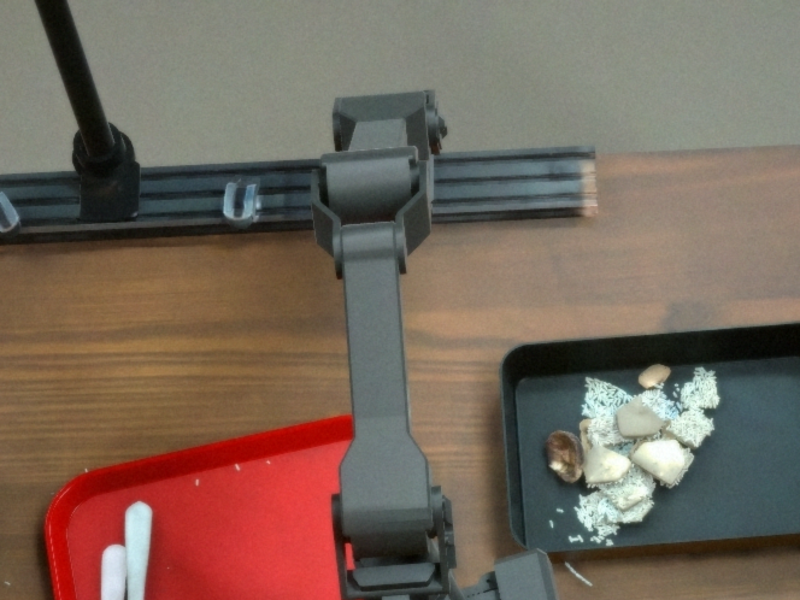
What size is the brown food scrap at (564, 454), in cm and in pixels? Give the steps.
Physical size ~ 4.1 cm
Opposite edges: (564, 431), (564, 480)
Apparent size = 480 - 431 = 49 px
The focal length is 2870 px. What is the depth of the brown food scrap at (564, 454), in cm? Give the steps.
Distance = focal length * physical size / apparent size = 2870 * 4.1 / 49 = 240.1 cm
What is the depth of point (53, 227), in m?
2.44
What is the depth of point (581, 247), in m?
2.42
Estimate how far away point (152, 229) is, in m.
2.44
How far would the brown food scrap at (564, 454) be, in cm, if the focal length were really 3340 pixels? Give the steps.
Distance = focal length * physical size / apparent size = 3340 * 4.1 / 49 = 279.5 cm
